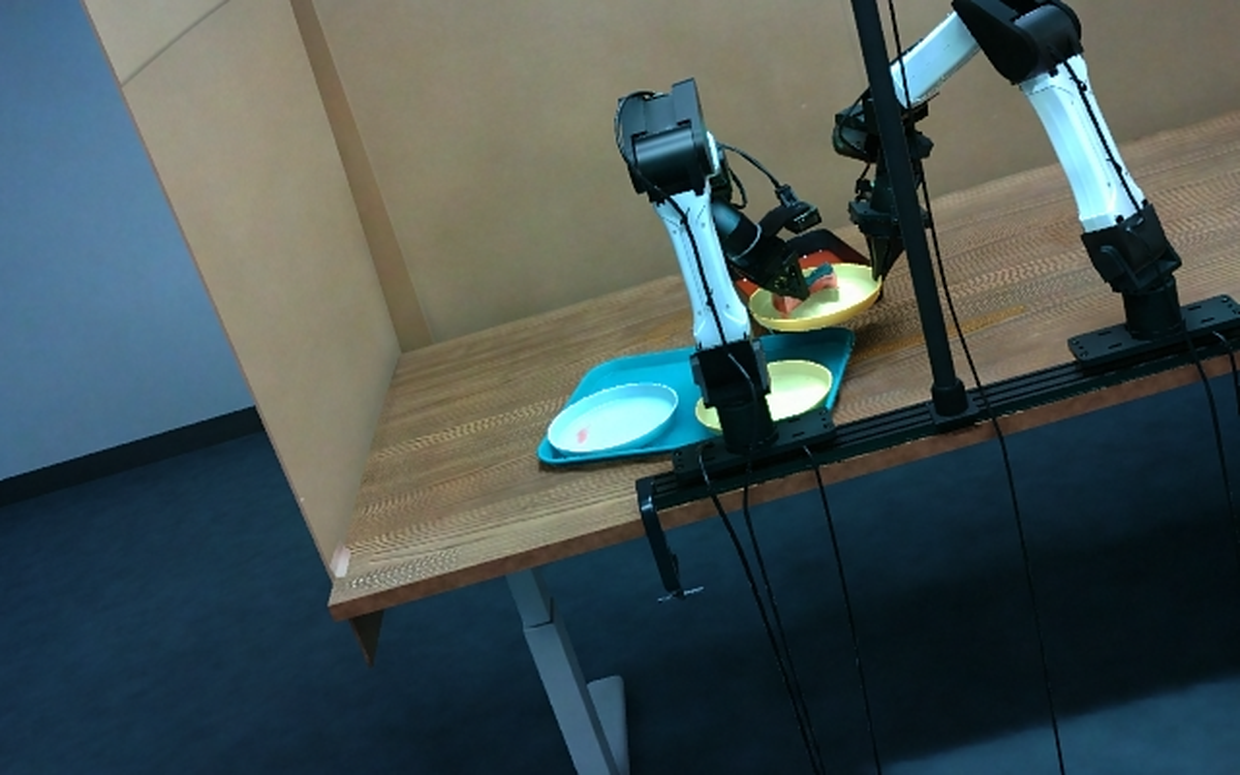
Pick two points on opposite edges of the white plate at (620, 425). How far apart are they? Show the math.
True size: about 17.9 cm
Edges: (548, 433), (675, 407)
Apparent size = sqrt((675 - 548)^2 + (433 - 407)^2) = 130 px
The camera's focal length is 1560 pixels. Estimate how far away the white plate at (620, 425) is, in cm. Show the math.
Depth = focal length * true size / apparent size = 1560 * 17.9 / 130 = 214.8 cm
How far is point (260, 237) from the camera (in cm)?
208.5
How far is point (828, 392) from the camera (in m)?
2.00
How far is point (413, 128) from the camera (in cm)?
251.2
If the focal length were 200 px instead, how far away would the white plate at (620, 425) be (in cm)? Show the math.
Depth = focal length * true size / apparent size = 200 * 17.9 / 130 = 27.5 cm
